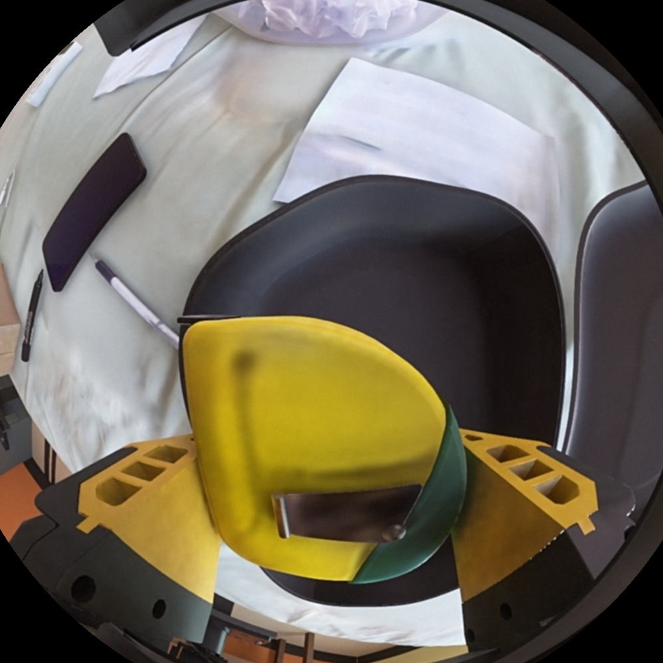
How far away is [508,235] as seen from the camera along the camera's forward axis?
4.61 inches

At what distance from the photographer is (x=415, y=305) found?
0.172 metres

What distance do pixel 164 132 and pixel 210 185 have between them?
0.283ft

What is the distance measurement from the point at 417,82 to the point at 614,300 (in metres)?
0.224

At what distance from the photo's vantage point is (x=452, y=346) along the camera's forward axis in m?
0.175

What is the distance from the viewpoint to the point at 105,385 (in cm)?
19.4

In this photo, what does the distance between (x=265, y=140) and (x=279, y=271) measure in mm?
111

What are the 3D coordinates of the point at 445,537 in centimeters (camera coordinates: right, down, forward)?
(3.5, 6.4, 6.0)

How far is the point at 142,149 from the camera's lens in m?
0.163

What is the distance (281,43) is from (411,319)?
289mm

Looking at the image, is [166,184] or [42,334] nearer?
[166,184]

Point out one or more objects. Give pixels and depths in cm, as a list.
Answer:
- black phone [128, 174]: 15.9 cm
- black marker pen [32, 303]: 17.6 cm

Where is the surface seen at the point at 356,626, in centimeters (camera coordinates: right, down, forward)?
(3.7, 46.9, 24.0)

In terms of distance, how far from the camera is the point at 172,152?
16.4 centimetres

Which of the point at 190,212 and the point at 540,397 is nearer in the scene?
the point at 540,397

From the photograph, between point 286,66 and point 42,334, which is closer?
point 286,66

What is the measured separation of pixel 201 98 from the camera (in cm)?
16.0

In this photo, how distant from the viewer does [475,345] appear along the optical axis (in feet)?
0.577
